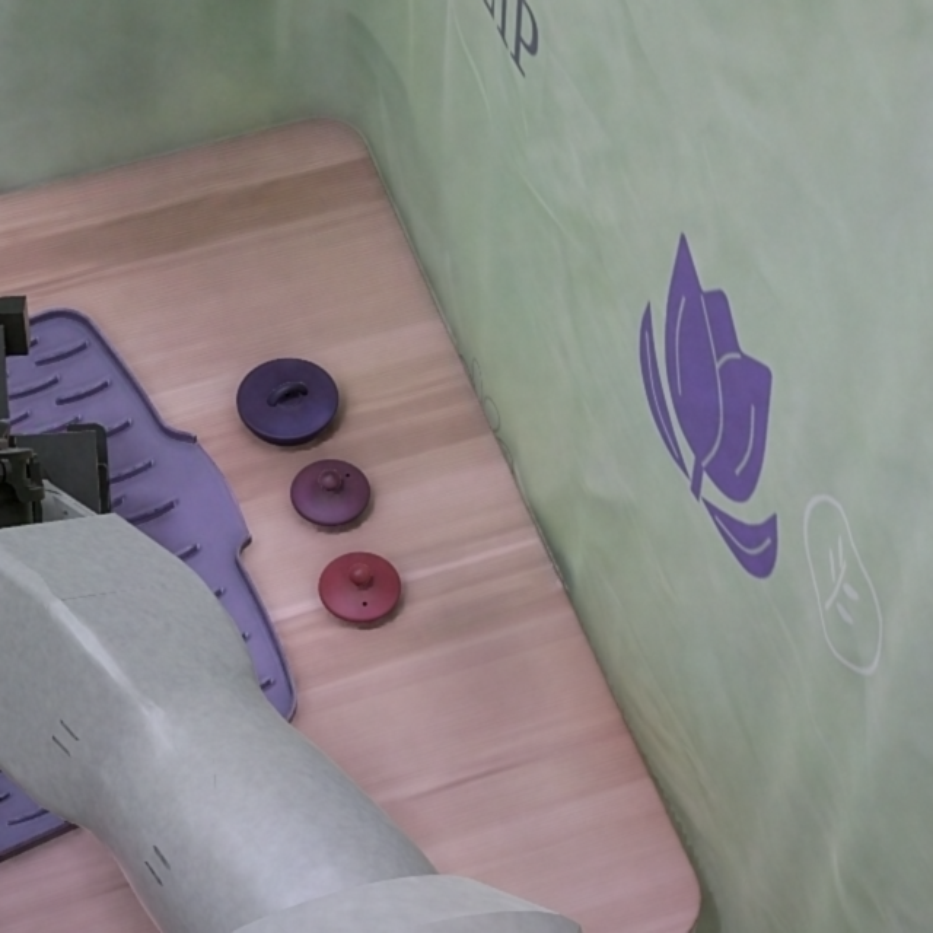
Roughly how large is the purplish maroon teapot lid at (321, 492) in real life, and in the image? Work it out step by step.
Real span ≈ 4.5 cm
Edge pixels: (290, 492), (369, 492)
Span in pixels = 369 − 290 = 79 px
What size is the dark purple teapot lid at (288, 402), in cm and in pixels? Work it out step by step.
Real span ≈ 5.9 cm
Edge pixels: (236, 402), (337, 402)
Span in pixels = 337 − 236 = 101 px
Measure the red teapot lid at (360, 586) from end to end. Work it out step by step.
Real span ≈ 4.6 cm
Edge pixels: (317, 586), (400, 586)
Span in pixels = 400 − 317 = 83 px
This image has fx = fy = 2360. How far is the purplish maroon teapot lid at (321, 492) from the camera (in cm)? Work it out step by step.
Depth = focal length × real span ÷ span in pixels = 2360 × 4.5 ÷ 79 = 134.4 cm
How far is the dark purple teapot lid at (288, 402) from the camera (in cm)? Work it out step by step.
Depth = focal length × real span ÷ span in pixels = 2360 × 5.9 ÷ 101 = 137.9 cm
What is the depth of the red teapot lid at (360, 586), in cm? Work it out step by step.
Depth = focal length × real span ÷ span in pixels = 2360 × 4.6 ÷ 83 = 130.8 cm
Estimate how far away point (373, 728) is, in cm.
126.0
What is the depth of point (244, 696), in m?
1.011
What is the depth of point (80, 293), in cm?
142.7
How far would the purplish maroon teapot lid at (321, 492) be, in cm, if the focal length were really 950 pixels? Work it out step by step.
Depth = focal length × real span ÷ span in pixels = 950 × 4.5 ÷ 79 = 54.1 cm
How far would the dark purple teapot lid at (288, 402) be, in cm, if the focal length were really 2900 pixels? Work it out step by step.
Depth = focal length × real span ÷ span in pixels = 2900 × 5.9 ÷ 101 = 169.4 cm
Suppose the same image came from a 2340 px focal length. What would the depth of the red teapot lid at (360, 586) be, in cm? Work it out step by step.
Depth = focal length × real span ÷ span in pixels = 2340 × 4.6 ÷ 83 = 129.7 cm
